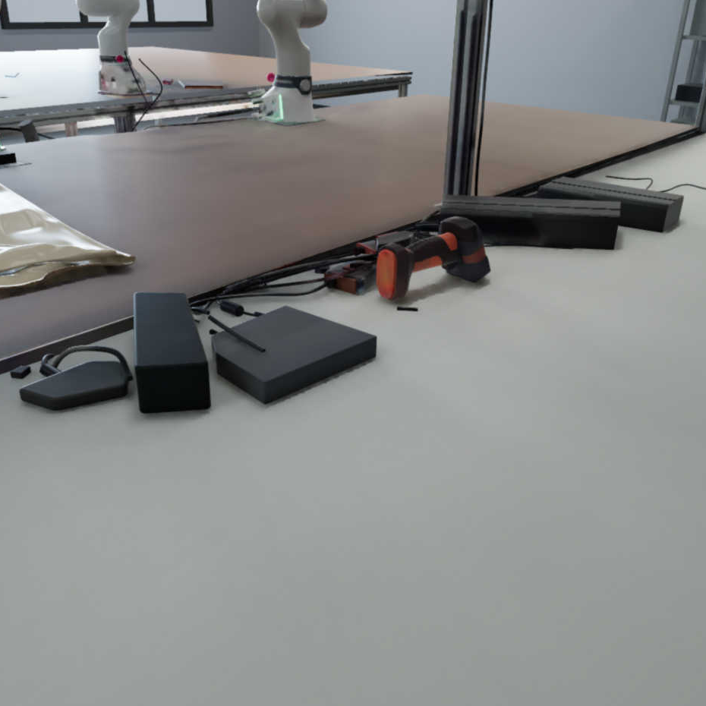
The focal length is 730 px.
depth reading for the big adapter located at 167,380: 28.6 in
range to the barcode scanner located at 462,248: 41.9 in
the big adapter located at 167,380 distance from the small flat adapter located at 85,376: 4.5 in
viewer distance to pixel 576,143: 85.4 in
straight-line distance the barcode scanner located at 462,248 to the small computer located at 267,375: 16.9 in
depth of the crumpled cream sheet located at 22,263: 40.6 in
